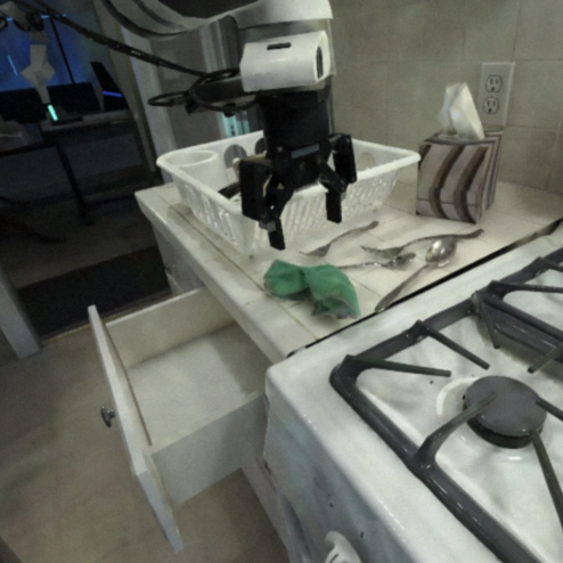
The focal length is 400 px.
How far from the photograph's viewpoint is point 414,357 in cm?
43.9

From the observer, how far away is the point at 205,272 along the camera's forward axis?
65.3 cm

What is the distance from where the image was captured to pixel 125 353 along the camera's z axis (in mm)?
725

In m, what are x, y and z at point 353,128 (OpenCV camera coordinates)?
(0.214, -0.449, 1.158)

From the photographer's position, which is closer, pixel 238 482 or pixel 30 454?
pixel 238 482

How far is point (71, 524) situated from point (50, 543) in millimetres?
63

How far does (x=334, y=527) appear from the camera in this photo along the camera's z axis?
1.136ft

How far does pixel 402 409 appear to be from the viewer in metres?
0.399

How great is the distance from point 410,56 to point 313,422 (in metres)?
0.876

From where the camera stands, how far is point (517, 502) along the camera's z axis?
1.002 ft

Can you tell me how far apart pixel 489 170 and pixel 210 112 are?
1676 millimetres

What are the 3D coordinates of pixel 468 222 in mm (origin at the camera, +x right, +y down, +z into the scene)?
(319, -100, 660)

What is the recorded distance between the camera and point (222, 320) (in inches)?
31.45

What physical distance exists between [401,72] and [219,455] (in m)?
0.907

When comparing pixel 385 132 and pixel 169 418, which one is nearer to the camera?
pixel 169 418

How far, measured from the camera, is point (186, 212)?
0.878 meters

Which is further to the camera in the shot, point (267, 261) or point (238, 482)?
point (238, 482)

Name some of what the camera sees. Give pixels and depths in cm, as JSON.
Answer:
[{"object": "green cloth", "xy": [288, 279], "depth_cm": 52.5}, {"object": "counter drawer", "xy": [192, 450], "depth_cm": 48.8}, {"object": "striped tissue box", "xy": [446, 165], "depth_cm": 63.9}, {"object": "white dish rack", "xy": [195, 181], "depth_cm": 66.3}]
